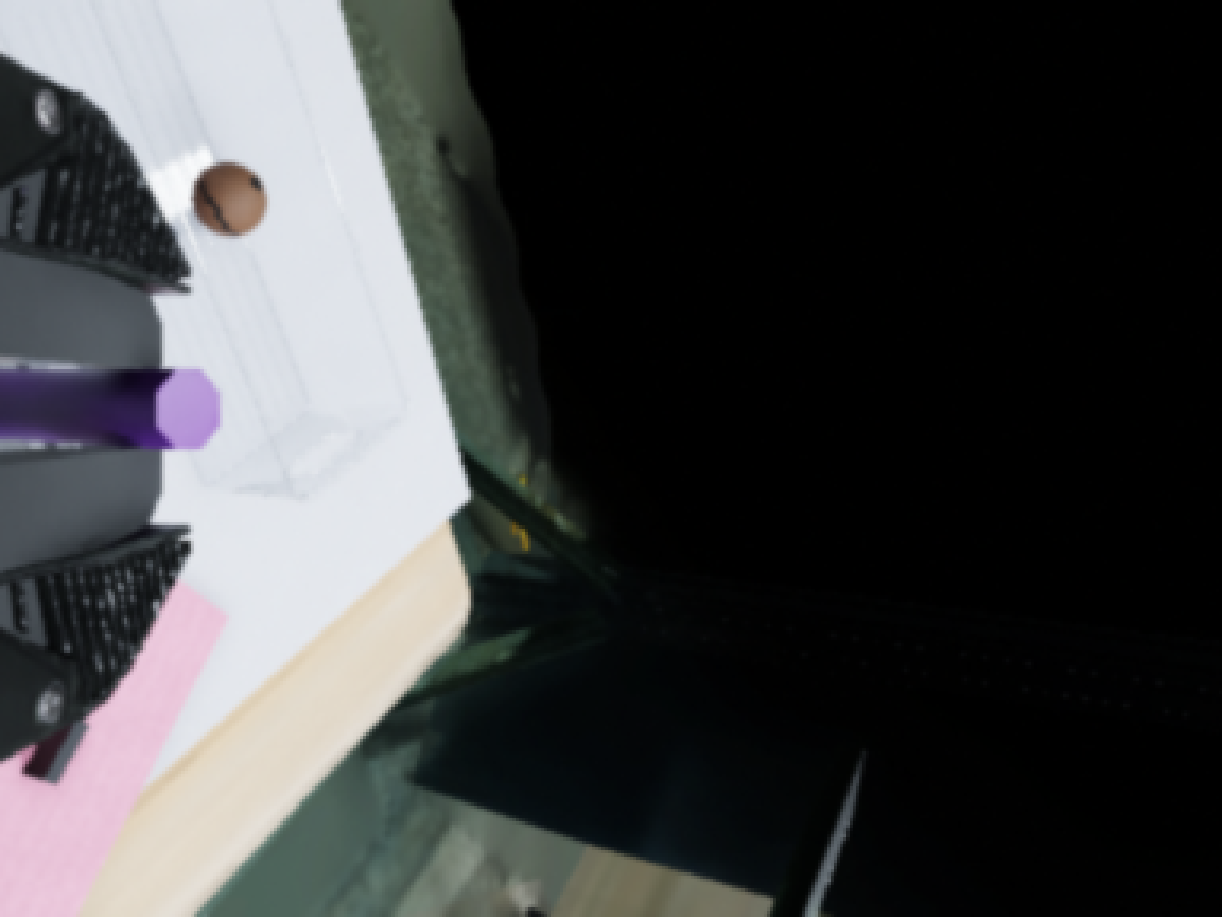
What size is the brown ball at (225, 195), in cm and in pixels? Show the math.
Real span ≈ 3.6 cm
Opposite edges: (202, 172), (257, 227)
Apparent span = √((257 - 202)² + (227 - 172)²) = 78 px
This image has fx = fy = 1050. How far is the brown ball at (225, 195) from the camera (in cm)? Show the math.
Depth = focal length · real span / apparent span = 1050 · 3.6 / 78 = 48.5 cm
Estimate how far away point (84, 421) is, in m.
0.187
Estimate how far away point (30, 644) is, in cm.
13.9
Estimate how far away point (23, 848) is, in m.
0.461
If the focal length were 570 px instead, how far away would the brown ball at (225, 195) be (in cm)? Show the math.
Depth = focal length · real span / apparent span = 570 · 3.6 / 78 = 26.3 cm
